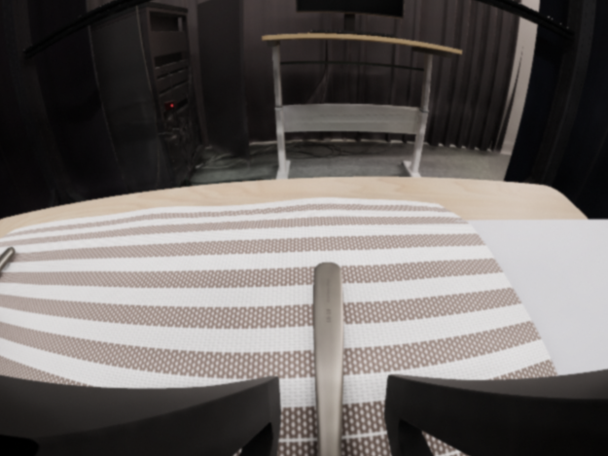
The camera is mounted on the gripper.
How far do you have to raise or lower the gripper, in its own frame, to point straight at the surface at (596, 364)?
Down: 1.8 centimeters.
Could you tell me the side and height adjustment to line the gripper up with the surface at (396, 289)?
Right: 3.2 centimeters and up: 2.2 centimeters.
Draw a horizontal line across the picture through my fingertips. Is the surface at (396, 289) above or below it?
Above.
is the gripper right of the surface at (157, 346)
Yes.
